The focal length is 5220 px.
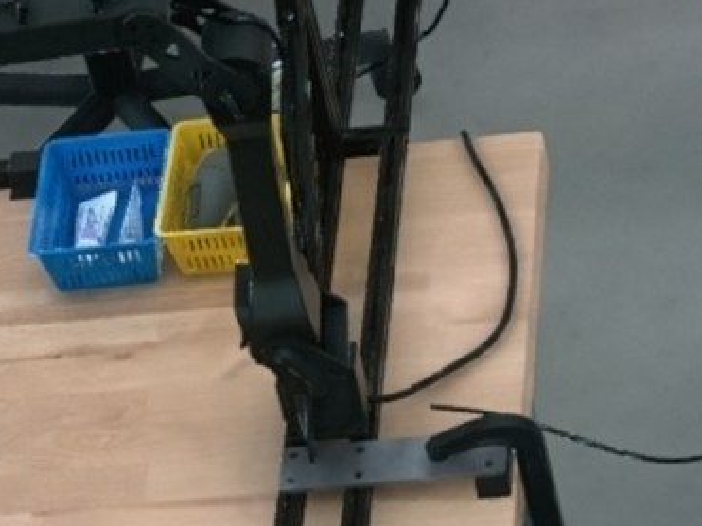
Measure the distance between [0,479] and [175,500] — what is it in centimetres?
15.7

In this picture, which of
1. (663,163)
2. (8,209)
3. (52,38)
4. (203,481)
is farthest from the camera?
(663,163)

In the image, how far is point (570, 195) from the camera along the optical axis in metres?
5.768

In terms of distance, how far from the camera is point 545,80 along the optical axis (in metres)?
5.932

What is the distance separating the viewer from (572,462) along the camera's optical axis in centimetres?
543.8

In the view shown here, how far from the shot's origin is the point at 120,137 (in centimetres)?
452.9

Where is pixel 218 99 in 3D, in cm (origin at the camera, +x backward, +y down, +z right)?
(-399.3, -12.5, -10.1)

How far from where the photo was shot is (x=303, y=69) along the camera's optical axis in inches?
172.40

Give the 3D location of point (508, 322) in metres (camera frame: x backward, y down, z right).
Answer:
(-4.335, 0.049, 0.130)

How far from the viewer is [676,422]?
5.457 m

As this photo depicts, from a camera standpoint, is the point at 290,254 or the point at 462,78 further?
the point at 462,78

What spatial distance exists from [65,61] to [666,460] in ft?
6.781

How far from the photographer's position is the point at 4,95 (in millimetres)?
5917

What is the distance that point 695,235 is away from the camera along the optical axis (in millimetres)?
5680

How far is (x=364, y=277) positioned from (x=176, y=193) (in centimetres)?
18.8

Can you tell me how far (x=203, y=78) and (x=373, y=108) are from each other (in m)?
1.961

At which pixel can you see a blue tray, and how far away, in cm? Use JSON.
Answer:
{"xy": [48, 227], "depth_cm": 448.3}

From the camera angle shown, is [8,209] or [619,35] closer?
[8,209]
